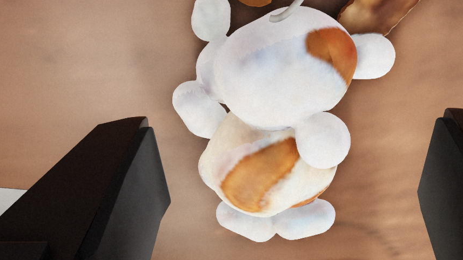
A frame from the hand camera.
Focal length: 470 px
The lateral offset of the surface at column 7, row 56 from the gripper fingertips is 7.6 cm to the left.
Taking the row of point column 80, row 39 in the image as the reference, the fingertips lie below it.
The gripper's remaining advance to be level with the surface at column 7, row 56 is 3.9 cm.
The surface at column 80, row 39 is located 6.8 cm from the end effector's fingertips.
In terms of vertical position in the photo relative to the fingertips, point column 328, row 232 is further down.
